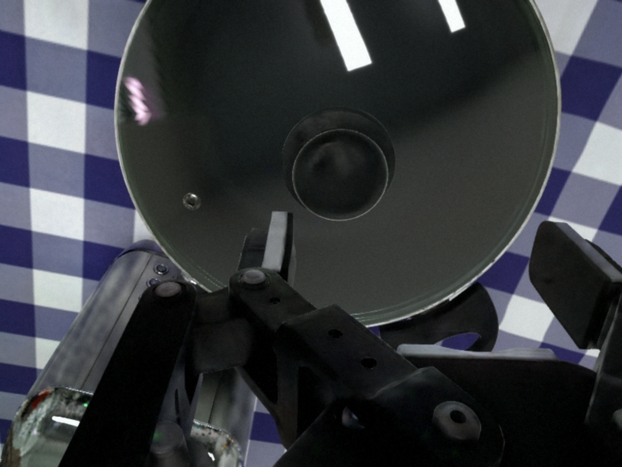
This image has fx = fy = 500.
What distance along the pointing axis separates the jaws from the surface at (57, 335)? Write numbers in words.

Two hundred twenty-nine millimetres

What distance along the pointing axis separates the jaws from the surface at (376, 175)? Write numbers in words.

Seventy-five millimetres

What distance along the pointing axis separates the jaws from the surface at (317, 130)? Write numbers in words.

Ninety-four millimetres

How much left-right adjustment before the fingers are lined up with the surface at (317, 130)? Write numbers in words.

Left by thirty-one millimetres

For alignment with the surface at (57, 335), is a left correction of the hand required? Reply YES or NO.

YES

